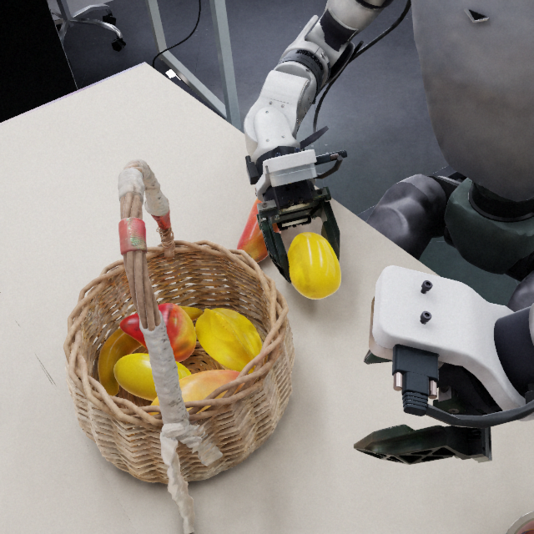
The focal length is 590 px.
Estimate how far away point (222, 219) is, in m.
0.746
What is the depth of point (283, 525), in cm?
48.5
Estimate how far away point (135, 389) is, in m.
0.531
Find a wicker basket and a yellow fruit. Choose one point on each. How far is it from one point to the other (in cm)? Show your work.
Wicker basket: pixel (180, 450), depth ≈ 47.1 cm
Yellow fruit: pixel (305, 261), depth ≈ 58.0 cm
Gap across the image ≈ 18.7 cm
Depth gap = 58.0 − 47.1 = 10.9 cm
Straight-line distance = √(gap across the image² + depth gap²) = √(18.7² + 10.9²) = 21.6 cm
